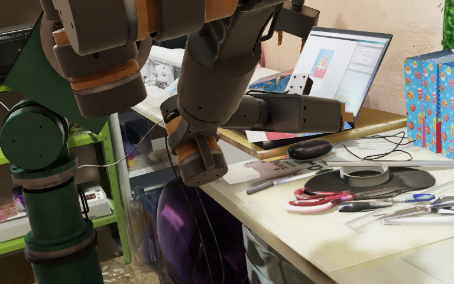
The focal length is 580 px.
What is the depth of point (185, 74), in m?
0.486
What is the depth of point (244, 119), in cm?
70.6
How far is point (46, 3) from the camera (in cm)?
64.2
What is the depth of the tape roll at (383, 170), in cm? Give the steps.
Real span ≈ 8.8 cm
Edges: (340, 175), (388, 171)
Span in the image = √((388 − 340)² + (175 − 171)²) = 48 px
Distance from the camera = focal length × real span ÷ span in the image = 580 × 8.8 ÷ 48 = 106.3 cm
